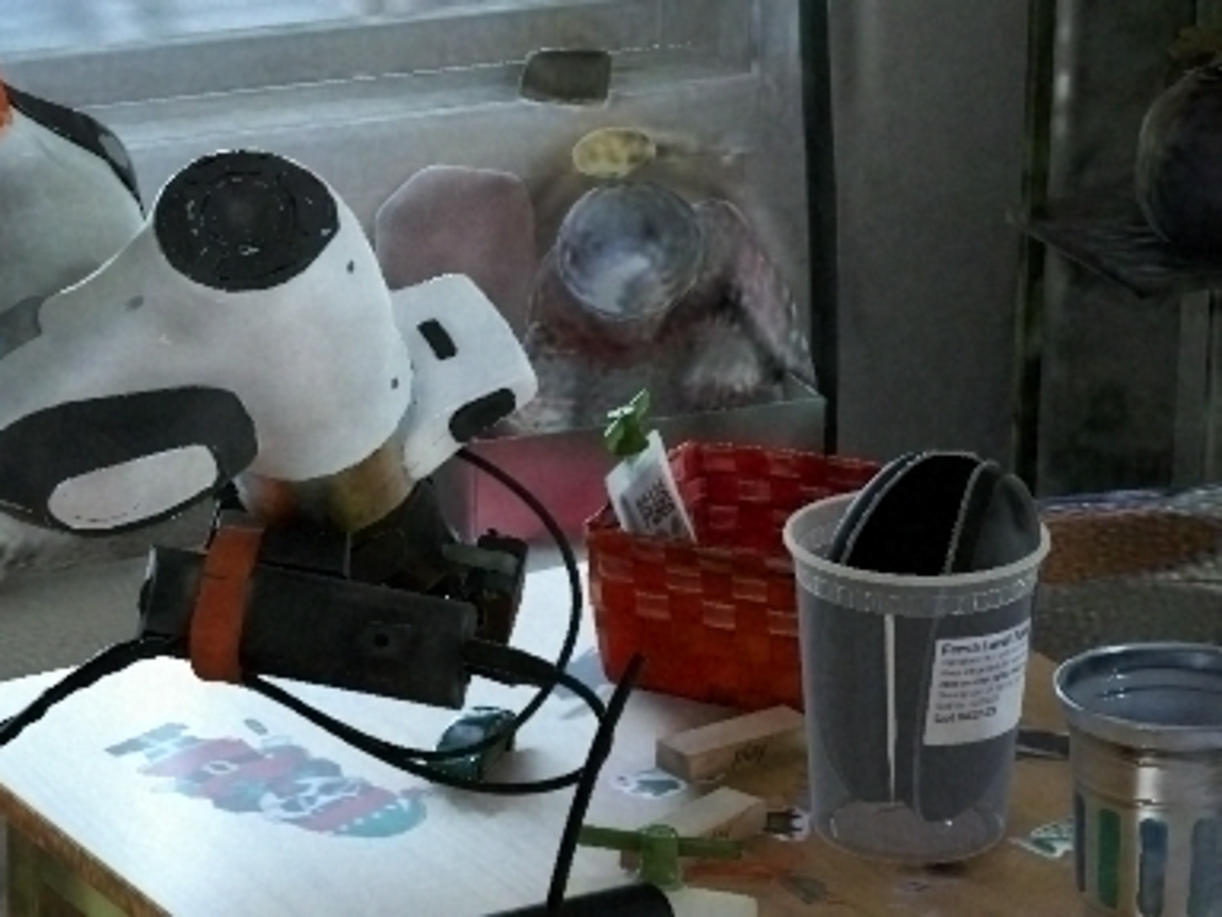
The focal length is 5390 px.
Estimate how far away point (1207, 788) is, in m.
2.203
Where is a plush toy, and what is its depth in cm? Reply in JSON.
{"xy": [612, 234], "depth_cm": 386.7}
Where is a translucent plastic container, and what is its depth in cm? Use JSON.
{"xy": [895, 670], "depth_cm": 232.5}
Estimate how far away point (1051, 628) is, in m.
3.562
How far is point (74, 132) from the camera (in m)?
2.173
